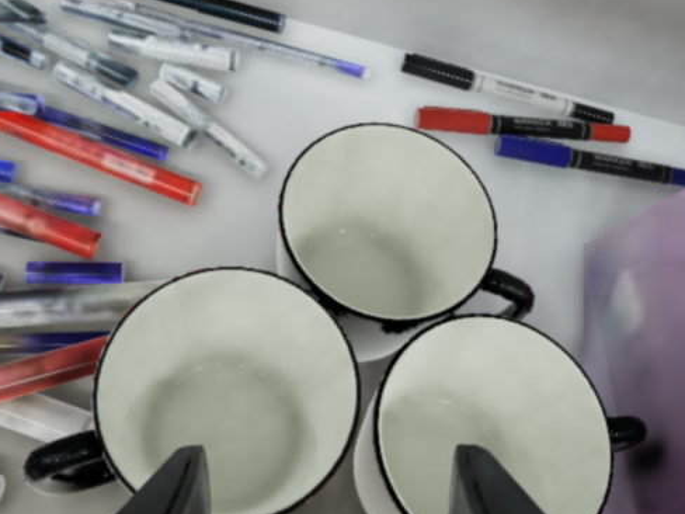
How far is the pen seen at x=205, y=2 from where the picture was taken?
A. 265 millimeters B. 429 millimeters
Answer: B
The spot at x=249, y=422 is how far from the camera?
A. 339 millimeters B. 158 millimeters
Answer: A
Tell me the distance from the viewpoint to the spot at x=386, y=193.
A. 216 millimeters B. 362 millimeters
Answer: B
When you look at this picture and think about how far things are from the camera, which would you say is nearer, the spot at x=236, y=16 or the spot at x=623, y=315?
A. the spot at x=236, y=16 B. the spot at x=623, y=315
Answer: B
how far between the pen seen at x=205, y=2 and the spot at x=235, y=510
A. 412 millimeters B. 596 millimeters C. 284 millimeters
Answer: C
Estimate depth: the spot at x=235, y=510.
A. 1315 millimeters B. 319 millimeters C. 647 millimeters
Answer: B
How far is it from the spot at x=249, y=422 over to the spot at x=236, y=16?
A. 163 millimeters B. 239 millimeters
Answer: B
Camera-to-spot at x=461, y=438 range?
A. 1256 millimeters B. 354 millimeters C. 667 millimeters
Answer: B
